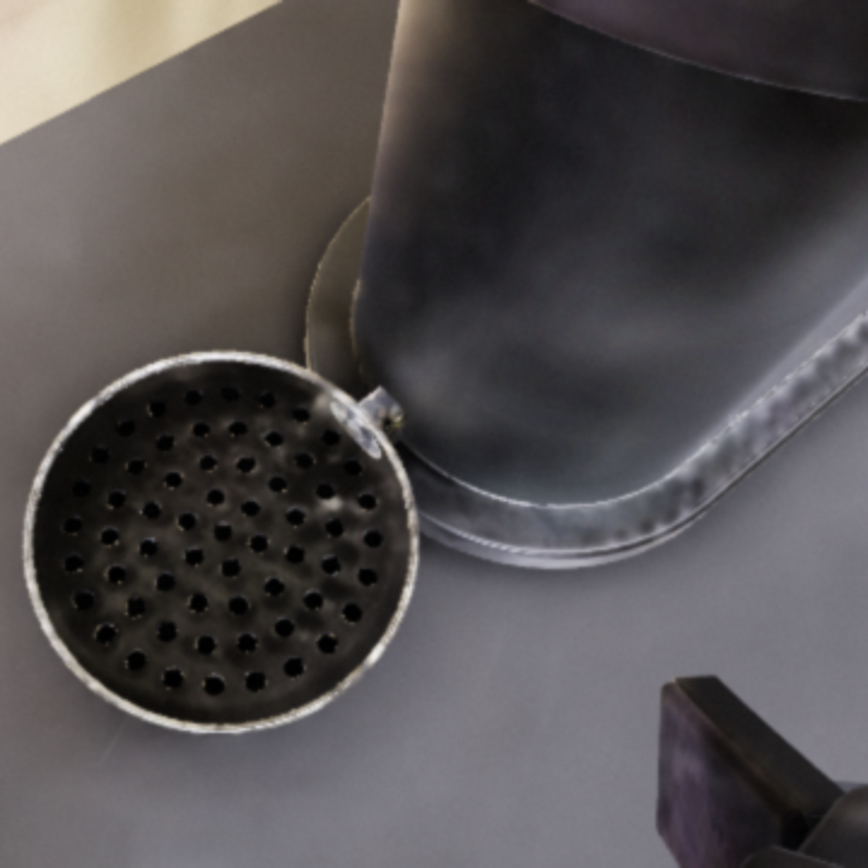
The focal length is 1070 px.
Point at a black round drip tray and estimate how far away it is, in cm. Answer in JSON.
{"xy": [290, 514], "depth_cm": 25.3}
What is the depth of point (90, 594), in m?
0.24
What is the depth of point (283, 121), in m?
0.33
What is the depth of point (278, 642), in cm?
23.5
